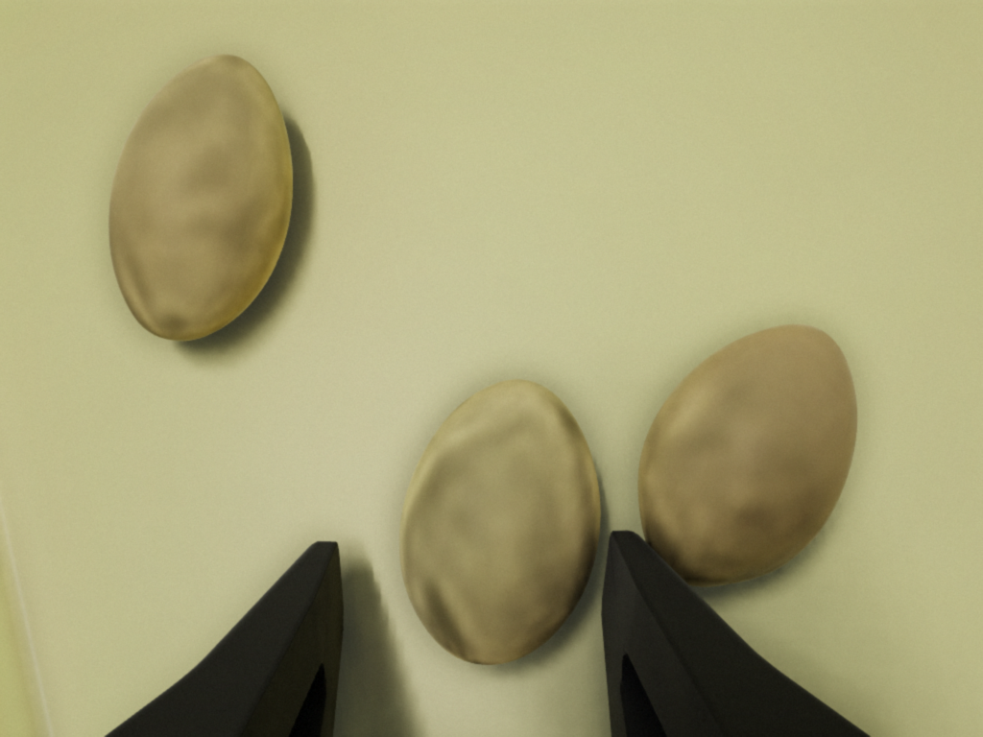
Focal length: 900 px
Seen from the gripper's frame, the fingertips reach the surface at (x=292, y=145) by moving 2.8 cm left, 4.0 cm up and 5.3 cm forward.
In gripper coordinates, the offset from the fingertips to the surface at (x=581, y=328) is 1.6 cm right, 2.1 cm up and 2.8 cm forward.
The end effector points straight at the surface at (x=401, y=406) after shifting 1.0 cm left and 1.2 cm up.
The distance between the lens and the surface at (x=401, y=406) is 12.7 cm.
